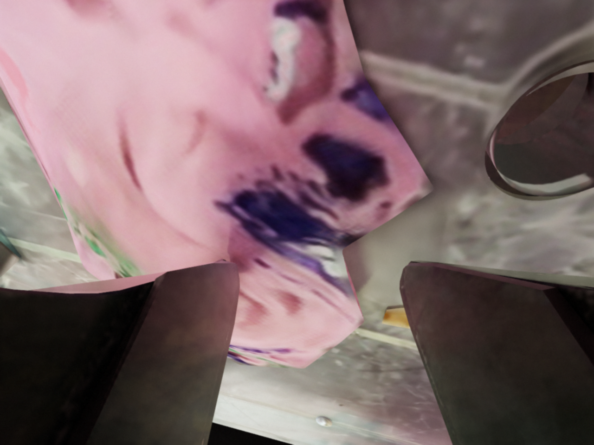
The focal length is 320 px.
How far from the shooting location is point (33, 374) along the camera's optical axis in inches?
1.13

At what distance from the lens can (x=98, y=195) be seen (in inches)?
3.91

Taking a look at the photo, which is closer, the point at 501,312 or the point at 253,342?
the point at 501,312

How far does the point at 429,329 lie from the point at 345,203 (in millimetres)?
43

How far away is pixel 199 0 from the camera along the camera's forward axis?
8.0 cm

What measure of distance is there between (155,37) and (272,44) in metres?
0.031

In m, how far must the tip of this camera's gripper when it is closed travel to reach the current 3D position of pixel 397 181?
0.035

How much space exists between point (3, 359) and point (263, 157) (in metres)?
0.071

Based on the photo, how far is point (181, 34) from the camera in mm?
82

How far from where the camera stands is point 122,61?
3.33 inches

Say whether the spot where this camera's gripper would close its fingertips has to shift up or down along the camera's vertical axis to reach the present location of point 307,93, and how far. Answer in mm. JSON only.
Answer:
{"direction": "up", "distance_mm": 46}

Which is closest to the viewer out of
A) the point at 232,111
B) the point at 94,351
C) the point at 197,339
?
the point at 94,351

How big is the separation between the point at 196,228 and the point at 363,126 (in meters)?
0.059

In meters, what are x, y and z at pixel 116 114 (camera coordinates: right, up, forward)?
(-0.051, 0.030, 0.089)

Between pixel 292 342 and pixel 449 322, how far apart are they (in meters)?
0.095

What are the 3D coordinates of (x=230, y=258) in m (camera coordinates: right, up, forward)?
(-0.023, -0.012, 0.107)

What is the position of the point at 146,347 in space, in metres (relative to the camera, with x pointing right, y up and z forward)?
(-0.021, -0.017, 0.044)

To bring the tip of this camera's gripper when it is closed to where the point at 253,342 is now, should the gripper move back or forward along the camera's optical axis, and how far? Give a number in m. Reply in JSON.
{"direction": "forward", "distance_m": 0.049}

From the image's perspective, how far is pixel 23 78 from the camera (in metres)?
0.090

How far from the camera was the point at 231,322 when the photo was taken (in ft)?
0.308

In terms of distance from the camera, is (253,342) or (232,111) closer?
(232,111)

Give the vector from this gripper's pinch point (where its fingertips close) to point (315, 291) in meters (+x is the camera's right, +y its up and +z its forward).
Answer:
(0.000, -0.016, 0.024)

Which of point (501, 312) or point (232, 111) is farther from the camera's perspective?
point (232, 111)

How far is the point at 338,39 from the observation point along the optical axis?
8.1cm

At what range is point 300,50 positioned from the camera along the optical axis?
0.268 ft

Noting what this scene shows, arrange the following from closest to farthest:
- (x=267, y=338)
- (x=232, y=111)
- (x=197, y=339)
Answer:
1. (x=197, y=339)
2. (x=232, y=111)
3. (x=267, y=338)

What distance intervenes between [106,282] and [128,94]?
59mm
